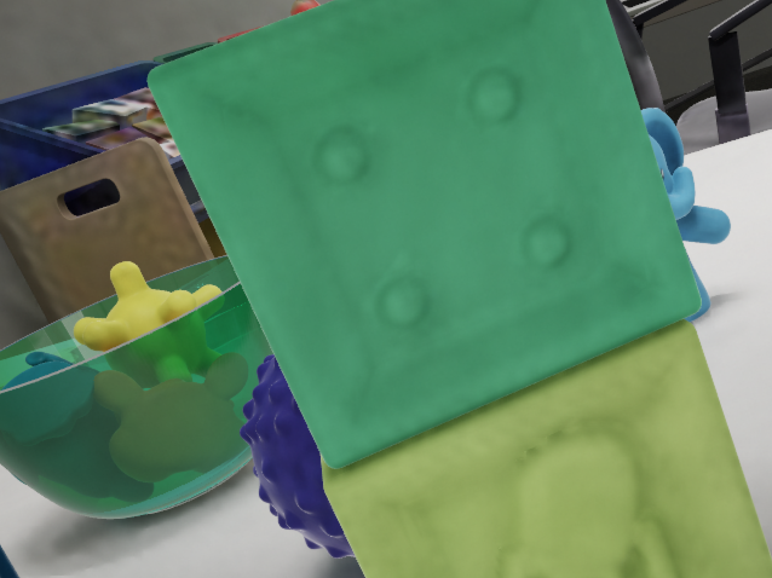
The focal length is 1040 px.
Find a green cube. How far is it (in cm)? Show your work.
Pixel: (507, 127)
Endpoints: (236, 273), (636, 98)
Size in pixels = sqrt((636 - 236)^2 + (273 - 98)^2) = 437 px
Real size ≈ 5.4 cm
Distance = focal length * real size / size in pixels = 1040 * 5.4 / 437 = 12.9 cm
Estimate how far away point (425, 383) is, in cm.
13.4
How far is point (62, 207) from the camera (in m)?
1.351
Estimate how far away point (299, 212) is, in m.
0.127
